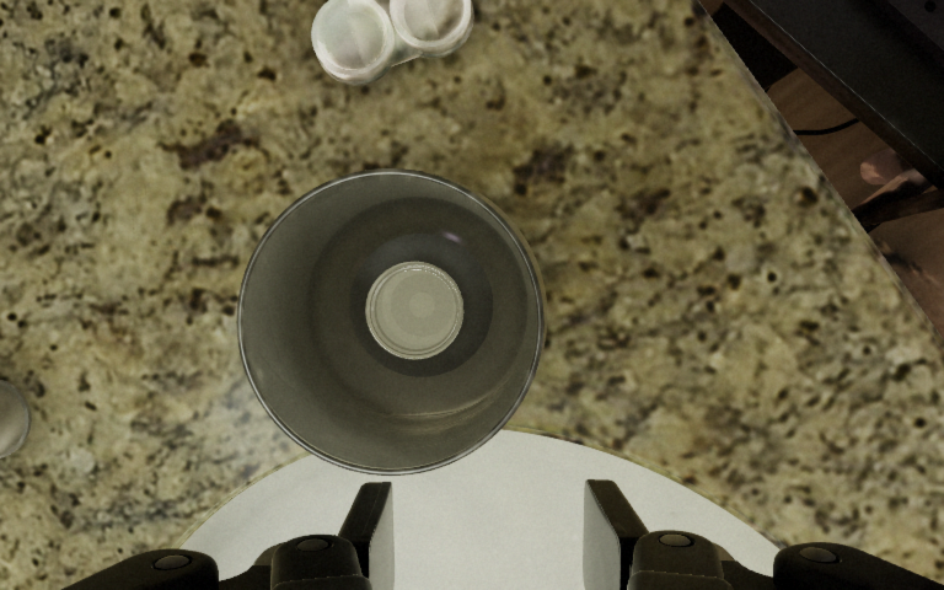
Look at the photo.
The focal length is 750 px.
Horizontal and vertical move so the jaws point at pixel (291, 387)?
Answer:
5.6 cm to the left and 2.0 cm up.
Horizontal and vertical move so the jaws point at pixel (497, 366)?
Answer:
0.6 cm to the right and 1.9 cm up.
Find the left/right offset of pixel (12, 417) relative to the tips of the gripper.
Answer:
Best guess: 18.4 cm to the left.
How far does the hand have to reach forward to get level with pixel (12, 417)?
Answer:
Around 13.8 cm forward.
What forward distance along the approach axis separates the fingertips from pixel (291, 387)?
Answer:
About 6.2 cm along the axis.
how far forward must the claw go to be level with pixel (497, 366)
Answer:
Around 12.1 cm forward.
